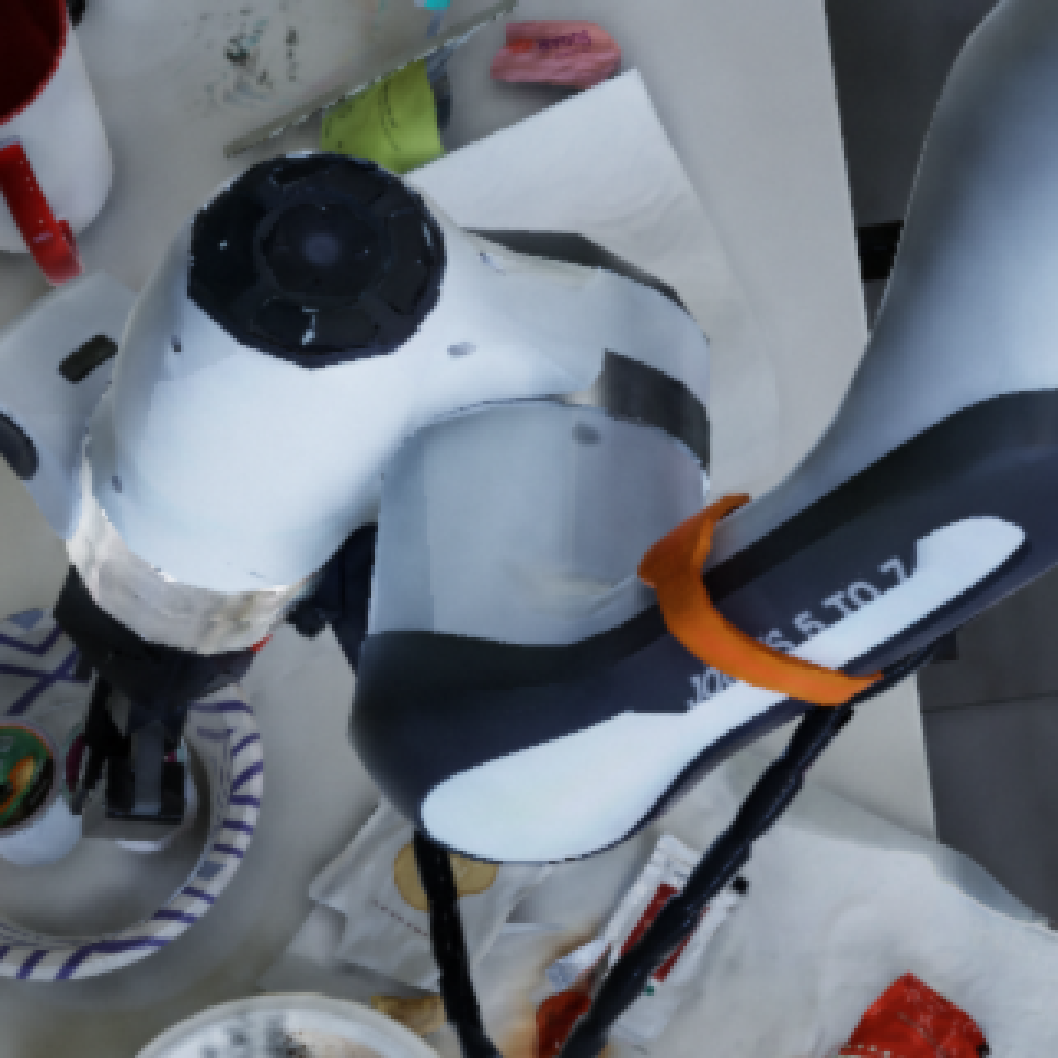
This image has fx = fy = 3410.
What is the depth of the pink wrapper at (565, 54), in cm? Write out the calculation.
Actual size ≈ 5.3 cm
Opposite edges: (496, 54), (621, 54)
Size in the image = 621 − 496 = 125 px
Distance = focal length × actual size ÷ size in the image = 3410 × 5.3 ÷ 125 = 144.6 cm
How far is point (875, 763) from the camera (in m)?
1.249
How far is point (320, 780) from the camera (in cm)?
129.9
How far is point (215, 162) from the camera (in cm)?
140.5
